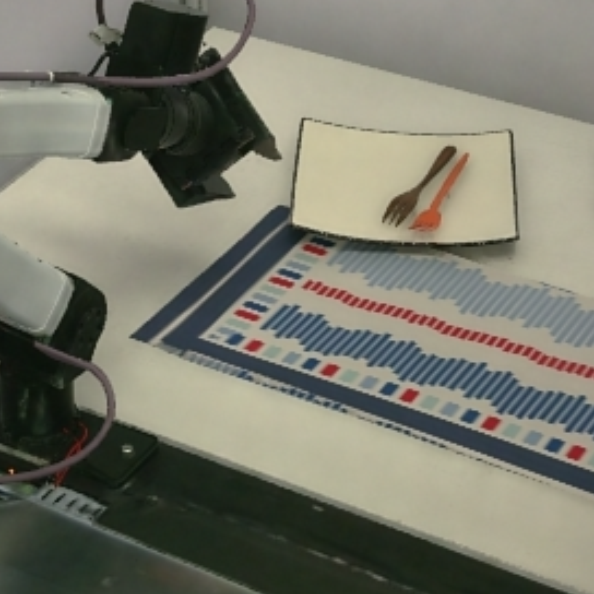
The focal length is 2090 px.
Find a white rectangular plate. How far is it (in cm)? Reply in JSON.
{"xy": [381, 167], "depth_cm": 210.7}
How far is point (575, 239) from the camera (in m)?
2.00
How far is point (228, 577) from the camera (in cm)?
159.4
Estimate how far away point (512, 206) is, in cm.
202.0
